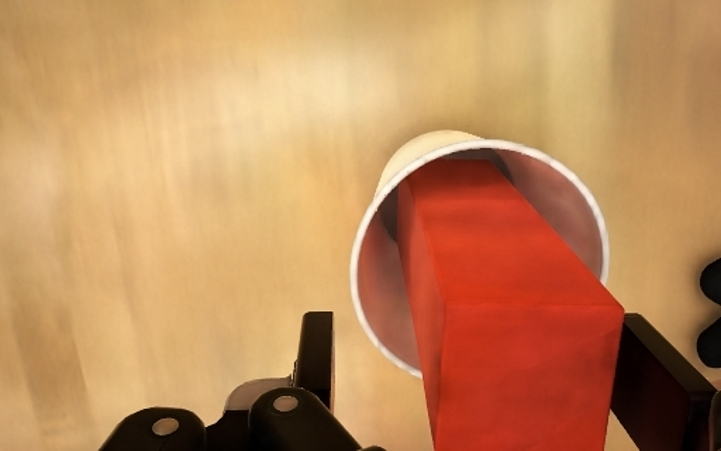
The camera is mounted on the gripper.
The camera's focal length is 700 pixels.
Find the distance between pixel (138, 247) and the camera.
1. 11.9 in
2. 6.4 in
1
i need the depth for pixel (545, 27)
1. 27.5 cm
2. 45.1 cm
1
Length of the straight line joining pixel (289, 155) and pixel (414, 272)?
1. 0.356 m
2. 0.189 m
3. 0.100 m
3
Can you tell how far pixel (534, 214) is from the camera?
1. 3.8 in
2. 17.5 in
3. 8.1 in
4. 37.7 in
3
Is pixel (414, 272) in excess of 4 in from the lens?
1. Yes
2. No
1
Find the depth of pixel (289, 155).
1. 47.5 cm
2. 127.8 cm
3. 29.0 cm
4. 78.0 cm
3
